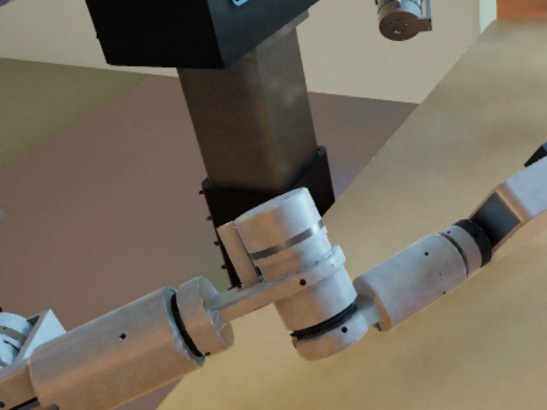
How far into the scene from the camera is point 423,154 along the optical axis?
3.238 feet

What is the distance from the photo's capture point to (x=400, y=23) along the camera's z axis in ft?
4.201

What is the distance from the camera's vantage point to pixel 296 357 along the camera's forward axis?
2.257 ft

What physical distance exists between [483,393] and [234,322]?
28.5 centimetres

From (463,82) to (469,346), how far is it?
2.157 ft

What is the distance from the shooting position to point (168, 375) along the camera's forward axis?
535 mm

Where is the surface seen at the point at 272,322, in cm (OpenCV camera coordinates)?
(-0.1, 13.0, 74.1)

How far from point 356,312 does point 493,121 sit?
2.010ft

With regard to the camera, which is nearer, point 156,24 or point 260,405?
point 260,405

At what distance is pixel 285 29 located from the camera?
82.3 cm

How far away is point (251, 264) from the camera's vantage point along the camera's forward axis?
543mm

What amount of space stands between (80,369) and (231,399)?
0.593ft

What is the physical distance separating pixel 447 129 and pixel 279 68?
13.17 inches

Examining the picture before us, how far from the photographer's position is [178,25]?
0.714m

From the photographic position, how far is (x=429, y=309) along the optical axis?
0.706m

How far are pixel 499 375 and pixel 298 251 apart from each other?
0.819ft

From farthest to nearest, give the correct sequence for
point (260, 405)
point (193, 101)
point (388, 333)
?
point (193, 101)
point (388, 333)
point (260, 405)

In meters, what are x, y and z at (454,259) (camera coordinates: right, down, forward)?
(0.156, 0.048, 0.564)

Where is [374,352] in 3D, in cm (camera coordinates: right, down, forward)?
(10.3, 15.0, 67.0)

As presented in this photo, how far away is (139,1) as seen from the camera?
72.2 centimetres

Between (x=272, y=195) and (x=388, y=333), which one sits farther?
(x=272, y=195)

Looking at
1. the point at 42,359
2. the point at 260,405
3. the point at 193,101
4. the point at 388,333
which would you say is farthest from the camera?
the point at 193,101

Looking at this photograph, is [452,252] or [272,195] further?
[272,195]
